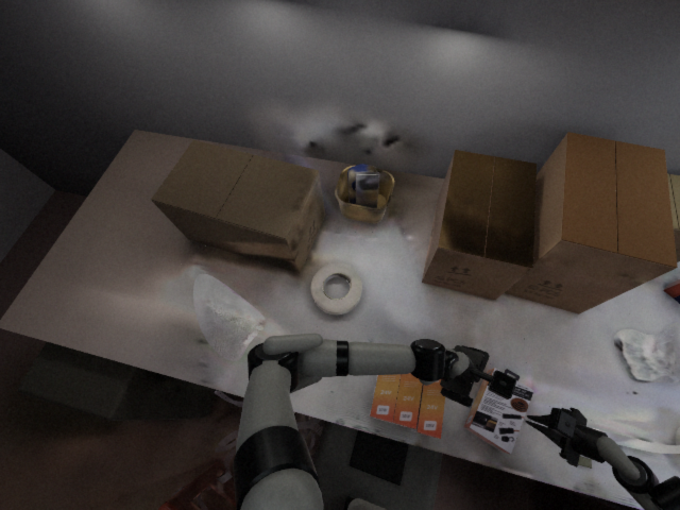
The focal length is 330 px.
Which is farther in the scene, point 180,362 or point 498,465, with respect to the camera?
point 180,362

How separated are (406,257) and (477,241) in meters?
0.285

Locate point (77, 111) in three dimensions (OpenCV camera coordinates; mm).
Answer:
(-1107, -606, 1388)

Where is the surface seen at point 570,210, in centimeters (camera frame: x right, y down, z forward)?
(51.3, -9.8, 73.5)

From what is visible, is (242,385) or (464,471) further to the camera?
(464,471)

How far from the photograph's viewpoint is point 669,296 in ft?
3.183

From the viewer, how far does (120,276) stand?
1089 millimetres

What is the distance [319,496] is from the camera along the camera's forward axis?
332mm

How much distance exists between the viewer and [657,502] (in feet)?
1.796

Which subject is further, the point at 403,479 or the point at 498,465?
the point at 403,479

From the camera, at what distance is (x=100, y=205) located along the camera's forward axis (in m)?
1.225

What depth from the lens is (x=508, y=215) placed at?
84.5 centimetres

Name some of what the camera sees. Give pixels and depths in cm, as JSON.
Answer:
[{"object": "translucent bag", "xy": [223, 335], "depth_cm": 98.2}, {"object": "white tape roll", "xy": [319, 288], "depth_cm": 100.4}, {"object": "crumpled plastic wrap", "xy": [632, 351], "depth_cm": 89.4}, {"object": "brown cardboard box", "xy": [279, 199], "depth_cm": 91.1}]

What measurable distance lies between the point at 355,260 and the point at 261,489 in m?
0.792

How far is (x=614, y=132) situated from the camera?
0.893m

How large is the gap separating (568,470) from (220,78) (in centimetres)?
145.6

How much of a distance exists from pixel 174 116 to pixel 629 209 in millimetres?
1451

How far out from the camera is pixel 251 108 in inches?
44.83
